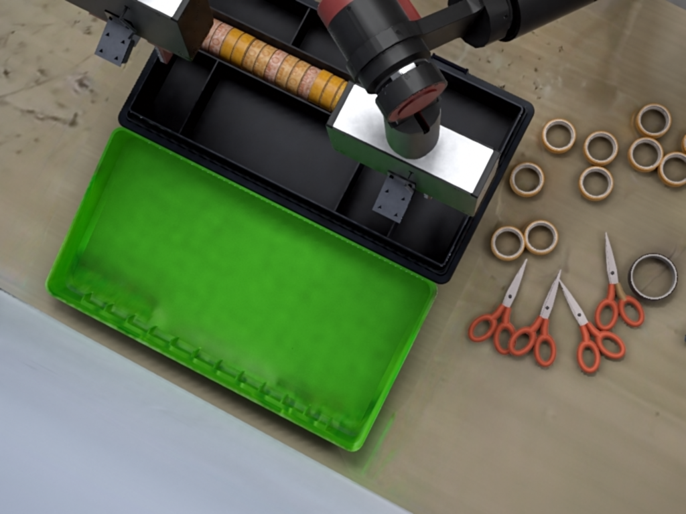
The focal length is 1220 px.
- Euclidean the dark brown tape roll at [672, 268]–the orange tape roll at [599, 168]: 0.4 ft
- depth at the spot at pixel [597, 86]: 4.2 ft
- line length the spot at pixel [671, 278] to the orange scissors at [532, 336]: 0.5 ft
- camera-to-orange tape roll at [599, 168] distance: 4.1 ft
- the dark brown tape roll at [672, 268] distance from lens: 4.1 ft
